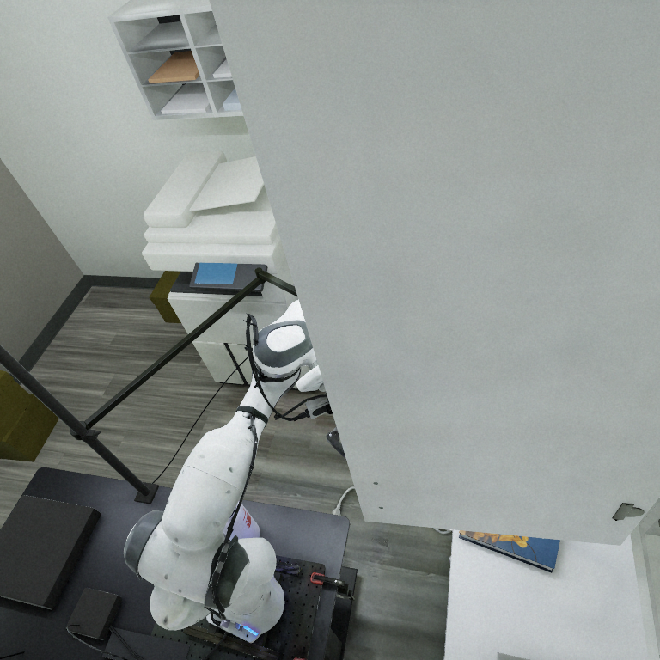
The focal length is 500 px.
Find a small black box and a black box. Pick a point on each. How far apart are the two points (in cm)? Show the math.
Small black box: pixel (103, 608), depth ≈ 147.1 cm
Black box: pixel (54, 534), depth ≈ 163.3 cm
Difference across the image ≈ 27.8 cm
Depth difference = 163.3 - 147.1 = 16.2 cm
Distance = √(difference across the image² + depth difference²) = √(27.8² + 16.2²) = 32.2 cm
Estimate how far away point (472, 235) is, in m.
0.413
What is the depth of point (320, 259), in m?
0.459
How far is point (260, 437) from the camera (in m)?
2.677
